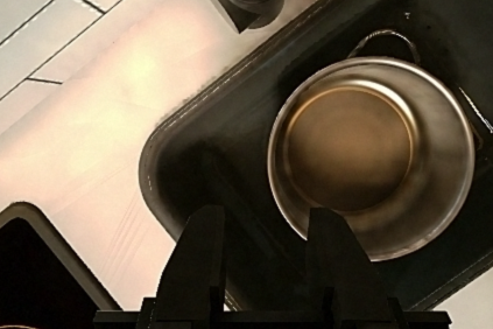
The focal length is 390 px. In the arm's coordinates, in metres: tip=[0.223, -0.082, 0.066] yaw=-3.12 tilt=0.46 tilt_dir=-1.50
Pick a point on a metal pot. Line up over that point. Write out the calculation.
Metal pot: at (345, 127)
Going straight down, the gripper lands at: (260, 169)
Gap right in the picture ≈ 0.061 m
Gap up in the picture ≈ 0.032 m
Picture right, in the arm's axes = (cos(yaw), sin(yaw)) = (cos(-3.12), sin(-3.12)) = (-1.000, -0.022)
Picture up, in the arm's axes = (-sin(yaw), cos(yaw)) = (0.022, -1.000)
Move = gap right * picture right + gap up * picture up = 0.061 * (-1.000, -0.022) + 0.032 * (0.022, -1.000) = (-0.060, -0.033) m
New position = tip + move = (0.223, -0.082) + (-0.060, -0.033) = (0.163, -0.115) m
Distance to move = sqrt((-0.060)^2 + (-0.033)^2) = 0.068 m
Already lined up (within 0.02 m)? 0.068 >= 0.02, so no
